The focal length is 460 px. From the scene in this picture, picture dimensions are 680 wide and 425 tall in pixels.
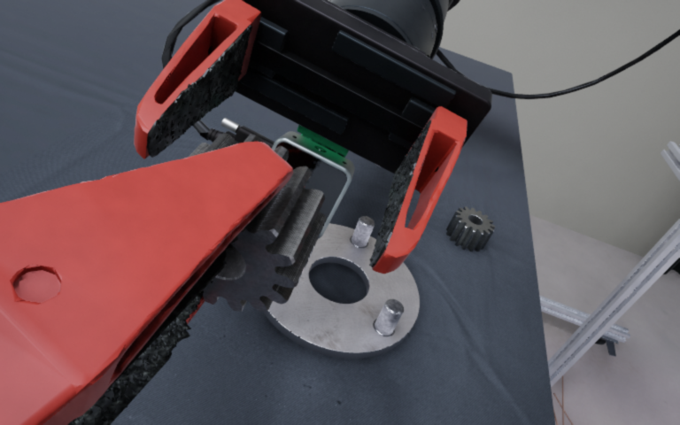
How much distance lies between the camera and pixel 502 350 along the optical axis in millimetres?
374

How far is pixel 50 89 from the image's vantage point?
492 millimetres

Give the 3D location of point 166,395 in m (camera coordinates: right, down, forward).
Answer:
(-0.103, 0.109, 0.276)

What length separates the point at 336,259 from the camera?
39.8 centimetres

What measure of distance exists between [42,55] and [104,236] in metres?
0.600

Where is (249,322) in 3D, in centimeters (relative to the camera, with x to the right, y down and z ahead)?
(-6.5, 7.9, 33.1)

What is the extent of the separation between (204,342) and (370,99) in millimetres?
208

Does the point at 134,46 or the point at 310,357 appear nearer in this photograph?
the point at 310,357

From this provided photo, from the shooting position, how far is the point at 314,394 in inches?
11.85

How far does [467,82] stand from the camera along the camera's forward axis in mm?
180

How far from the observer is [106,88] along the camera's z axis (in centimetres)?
52.4

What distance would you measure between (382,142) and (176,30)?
0.131 metres

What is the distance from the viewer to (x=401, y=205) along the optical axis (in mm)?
141

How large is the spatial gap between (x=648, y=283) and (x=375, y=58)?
122.4cm

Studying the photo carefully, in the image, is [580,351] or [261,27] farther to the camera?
[580,351]

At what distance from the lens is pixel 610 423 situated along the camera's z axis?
4.960 ft

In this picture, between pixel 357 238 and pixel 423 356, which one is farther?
pixel 357 238
